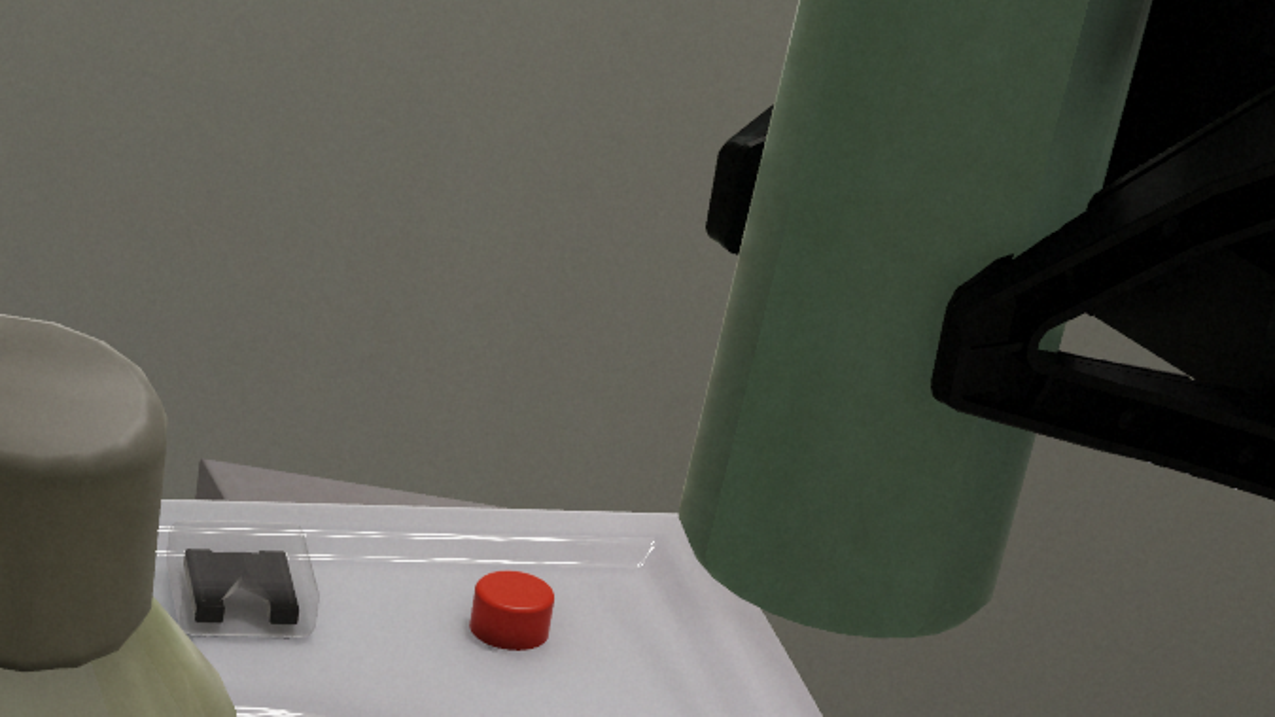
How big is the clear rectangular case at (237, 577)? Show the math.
Physical span ≈ 5.2 cm
Edge pixels: (168, 576), (315, 579)
Apparent span = √((315 − 168)² + (579 − 576)²) = 147 px
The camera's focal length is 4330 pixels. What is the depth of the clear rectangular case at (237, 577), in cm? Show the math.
Depth = focal length × physical span / apparent span = 4330 × 5.2 / 147 = 153.2 cm
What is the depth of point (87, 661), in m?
0.39
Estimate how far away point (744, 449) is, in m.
0.52
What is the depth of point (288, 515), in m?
1.56
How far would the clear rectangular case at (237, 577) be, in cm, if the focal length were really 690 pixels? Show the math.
Depth = focal length × physical span / apparent span = 690 × 5.2 / 147 = 24.4 cm
